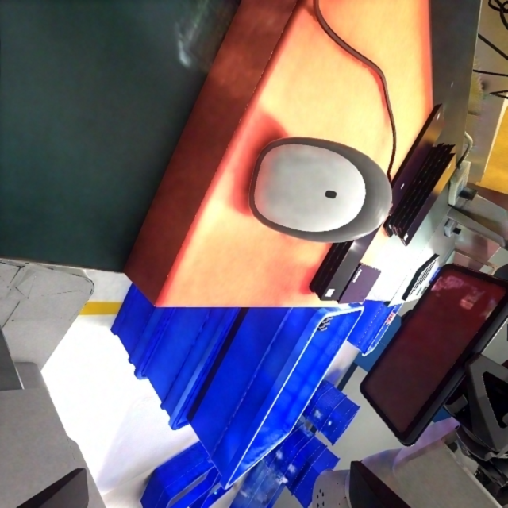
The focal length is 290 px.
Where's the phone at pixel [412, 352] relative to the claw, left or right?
Right.
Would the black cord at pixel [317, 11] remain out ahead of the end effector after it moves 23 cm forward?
No.
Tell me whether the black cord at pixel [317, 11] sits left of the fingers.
No.
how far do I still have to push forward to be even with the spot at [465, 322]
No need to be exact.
15 cm.
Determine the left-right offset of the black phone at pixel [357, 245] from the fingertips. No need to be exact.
Right 15 cm.
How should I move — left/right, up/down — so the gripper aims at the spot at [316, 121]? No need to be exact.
Right 6 cm / up 17 cm.
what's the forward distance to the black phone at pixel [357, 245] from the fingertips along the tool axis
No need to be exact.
31 cm.
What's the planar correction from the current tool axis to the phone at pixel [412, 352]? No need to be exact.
Right 17 cm / down 4 cm.
